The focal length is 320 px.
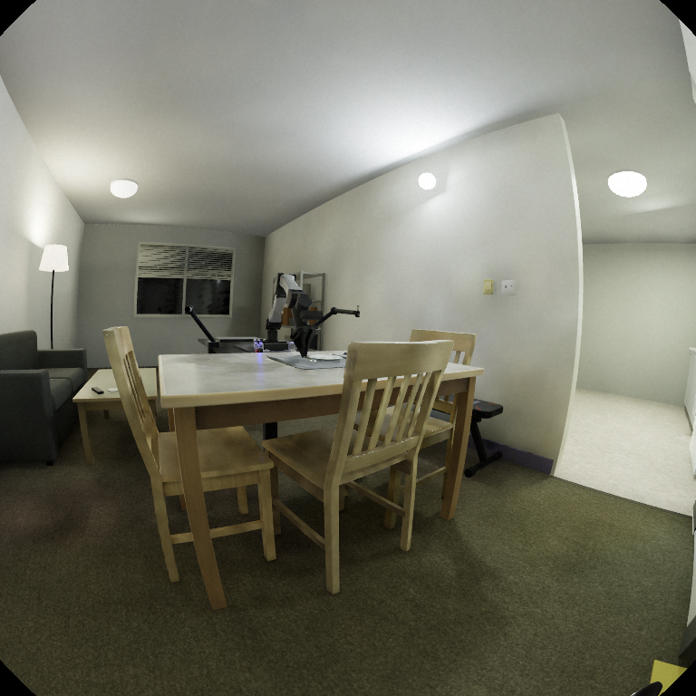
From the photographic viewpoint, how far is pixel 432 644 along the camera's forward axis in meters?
0.66

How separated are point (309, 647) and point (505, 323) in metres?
2.13

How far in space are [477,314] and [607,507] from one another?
1612mm

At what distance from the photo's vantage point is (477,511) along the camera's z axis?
142.0 cm

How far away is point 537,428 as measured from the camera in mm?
1840

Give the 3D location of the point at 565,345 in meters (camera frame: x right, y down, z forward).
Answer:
(1.355, -0.014, 1.687)

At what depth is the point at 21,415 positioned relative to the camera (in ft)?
3.82

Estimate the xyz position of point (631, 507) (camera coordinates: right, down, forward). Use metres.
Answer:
(1.616, 0.908, 1.168)

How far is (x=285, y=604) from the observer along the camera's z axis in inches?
32.63

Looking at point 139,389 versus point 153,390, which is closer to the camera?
point 139,389

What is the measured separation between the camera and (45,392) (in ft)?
4.27

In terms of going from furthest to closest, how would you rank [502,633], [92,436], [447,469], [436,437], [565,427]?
[92,436] → [565,427] → [447,469] → [436,437] → [502,633]

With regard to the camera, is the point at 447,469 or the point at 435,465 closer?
the point at 447,469

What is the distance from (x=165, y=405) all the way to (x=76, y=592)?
2.941ft

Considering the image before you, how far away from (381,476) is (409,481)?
0.77 metres

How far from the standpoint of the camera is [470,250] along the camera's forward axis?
2.27 m

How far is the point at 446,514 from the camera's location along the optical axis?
4.488ft
